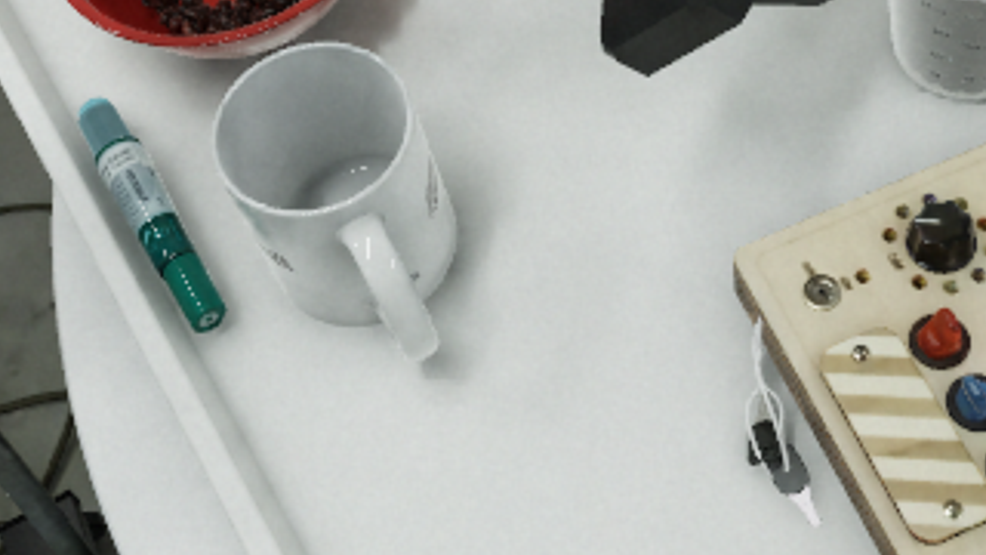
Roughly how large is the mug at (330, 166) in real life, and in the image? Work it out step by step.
Real size ~ 13.6 cm
Edge pixels: (274, 54), (425, 357)
Size in the image = sqrt((425 - 274)**2 + (357 - 54)**2) = 339 px
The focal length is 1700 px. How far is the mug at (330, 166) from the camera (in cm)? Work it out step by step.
Distance from the camera = focal length * real size / size in the image = 1700 * 13.6 / 339 = 68.2 cm
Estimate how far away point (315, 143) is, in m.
0.741
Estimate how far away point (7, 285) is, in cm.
163.2
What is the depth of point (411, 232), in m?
0.684
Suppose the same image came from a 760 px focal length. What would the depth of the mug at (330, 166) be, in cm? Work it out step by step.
Distance from the camera = focal length * real size / size in the image = 760 * 13.6 / 339 = 30.5 cm
